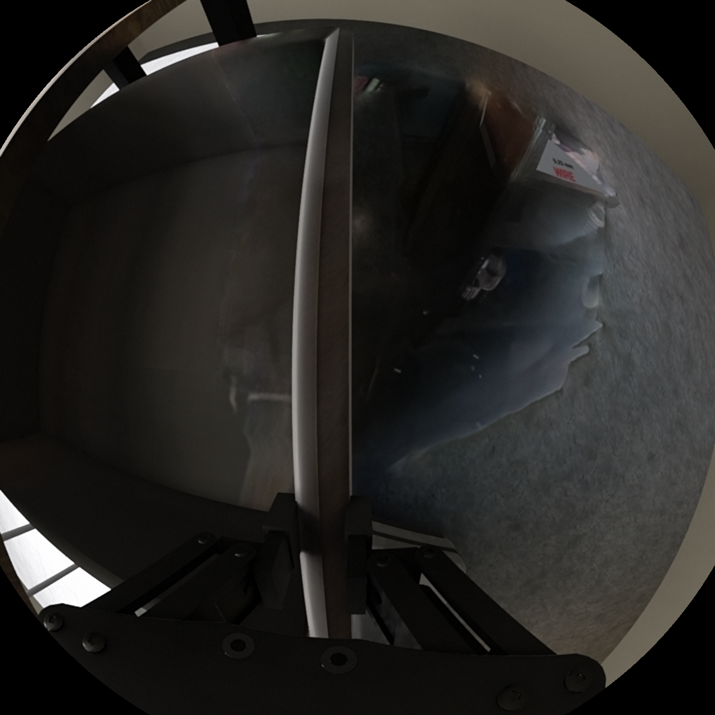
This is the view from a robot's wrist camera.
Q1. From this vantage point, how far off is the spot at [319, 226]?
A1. ~7.3 centimeters.

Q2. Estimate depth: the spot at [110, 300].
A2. ~17.7 centimeters.

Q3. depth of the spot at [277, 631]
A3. ~7.3 centimeters.

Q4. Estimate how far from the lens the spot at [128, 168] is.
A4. ~17.4 centimeters.

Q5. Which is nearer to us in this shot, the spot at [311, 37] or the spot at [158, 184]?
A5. The spot at [311, 37].

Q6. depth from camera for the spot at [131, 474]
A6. ~16.5 centimeters.

